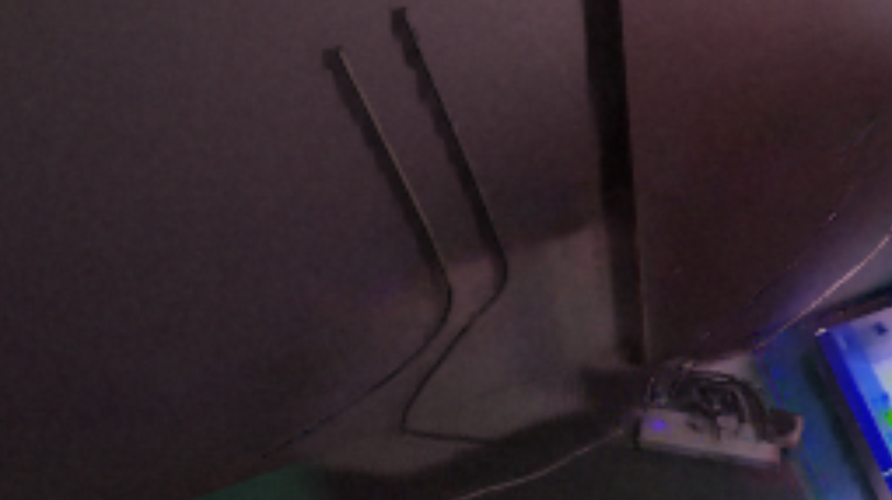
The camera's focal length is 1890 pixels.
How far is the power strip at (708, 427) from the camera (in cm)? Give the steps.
True size ~ 26.6 cm
Endpoints: (644, 416), (797, 443)
Apparent size = sqrt((797 - 644)**2 + (443 - 416)**2) = 155 px
Depth = focal length * true size / apparent size = 1890 * 26.6 / 155 = 324.3 cm
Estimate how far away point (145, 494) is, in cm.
324.5
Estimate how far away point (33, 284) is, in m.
2.645
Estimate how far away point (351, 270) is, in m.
2.856
